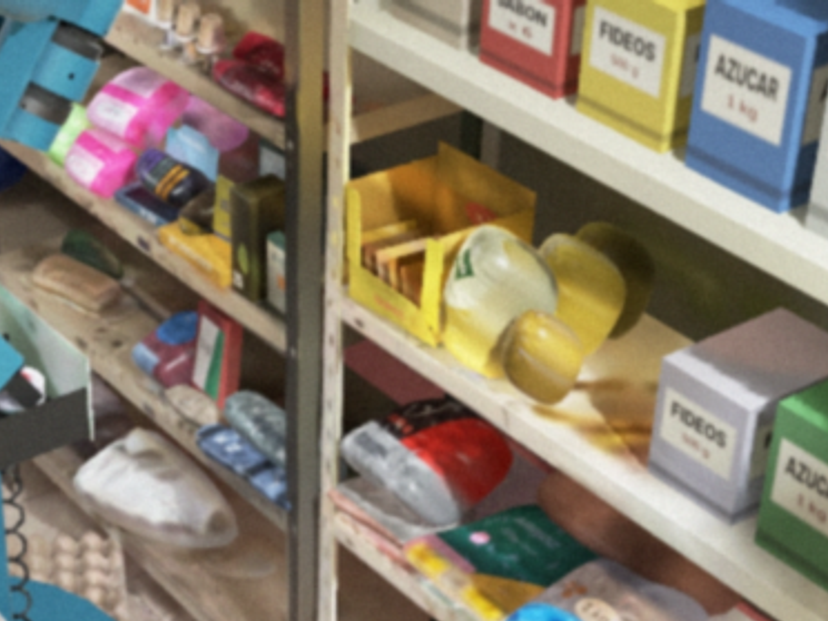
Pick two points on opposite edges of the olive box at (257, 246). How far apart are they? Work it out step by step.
Actual size ≈ 17.5 cm
Endpoints: (257, 178), (257, 300)
Size in the image = 300 − 178 = 122 px
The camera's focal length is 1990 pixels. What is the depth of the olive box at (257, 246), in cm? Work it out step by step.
Depth = focal length × actual size ÷ size in the image = 1990 × 17.5 ÷ 122 = 285.5 cm
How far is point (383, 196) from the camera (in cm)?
263.2
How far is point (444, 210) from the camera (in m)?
2.682
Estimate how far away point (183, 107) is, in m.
3.133
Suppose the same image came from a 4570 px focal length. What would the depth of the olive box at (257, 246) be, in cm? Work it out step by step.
Depth = focal length × actual size ÷ size in the image = 4570 × 17.5 ÷ 122 = 655.5 cm
